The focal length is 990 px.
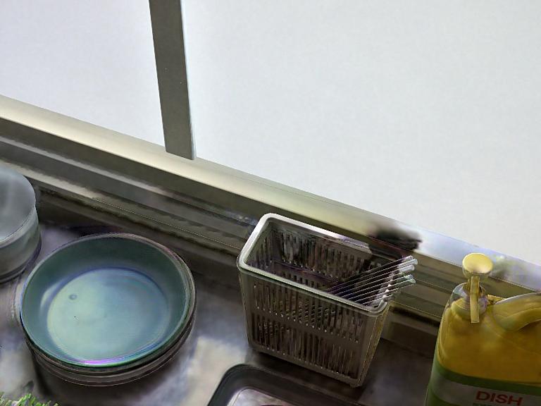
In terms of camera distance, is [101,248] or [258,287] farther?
[101,248]

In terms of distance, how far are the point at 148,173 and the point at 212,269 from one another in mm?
144

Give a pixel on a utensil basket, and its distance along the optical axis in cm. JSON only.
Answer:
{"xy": [320, 342], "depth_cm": 109.3}

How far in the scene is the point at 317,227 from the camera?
1.14m

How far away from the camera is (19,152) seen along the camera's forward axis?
1.26 metres

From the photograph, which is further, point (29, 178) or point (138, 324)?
point (29, 178)

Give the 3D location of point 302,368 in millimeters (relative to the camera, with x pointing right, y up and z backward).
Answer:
(37, -192, -1151)

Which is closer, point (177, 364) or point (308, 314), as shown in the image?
point (308, 314)

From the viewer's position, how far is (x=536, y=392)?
0.97 metres

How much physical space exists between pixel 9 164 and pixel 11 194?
8.5cm

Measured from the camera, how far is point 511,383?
971 millimetres

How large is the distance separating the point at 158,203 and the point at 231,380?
0.775ft

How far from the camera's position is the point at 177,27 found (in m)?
1.05

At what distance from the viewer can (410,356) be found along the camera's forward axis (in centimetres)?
116.2

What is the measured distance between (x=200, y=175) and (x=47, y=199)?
22.9cm

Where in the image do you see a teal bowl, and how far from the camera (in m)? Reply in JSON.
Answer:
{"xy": [120, 292], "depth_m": 1.200}

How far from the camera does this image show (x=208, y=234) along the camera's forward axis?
1197 mm

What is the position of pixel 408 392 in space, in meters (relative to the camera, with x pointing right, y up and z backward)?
(0.158, -0.217, -1.128)

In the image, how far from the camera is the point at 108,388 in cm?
113.3
